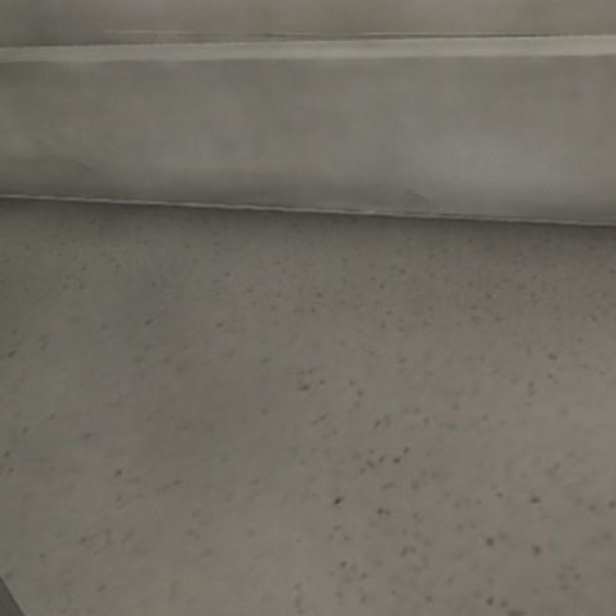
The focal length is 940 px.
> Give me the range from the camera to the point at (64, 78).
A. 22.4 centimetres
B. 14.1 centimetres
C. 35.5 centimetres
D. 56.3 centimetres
D.
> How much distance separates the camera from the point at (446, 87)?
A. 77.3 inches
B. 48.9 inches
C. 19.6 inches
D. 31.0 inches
C.
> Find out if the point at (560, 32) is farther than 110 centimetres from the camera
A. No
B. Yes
A.
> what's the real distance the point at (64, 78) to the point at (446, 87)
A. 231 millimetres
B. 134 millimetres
A.
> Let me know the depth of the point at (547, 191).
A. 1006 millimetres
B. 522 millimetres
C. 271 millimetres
B.
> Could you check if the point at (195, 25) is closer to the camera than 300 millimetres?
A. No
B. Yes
A.
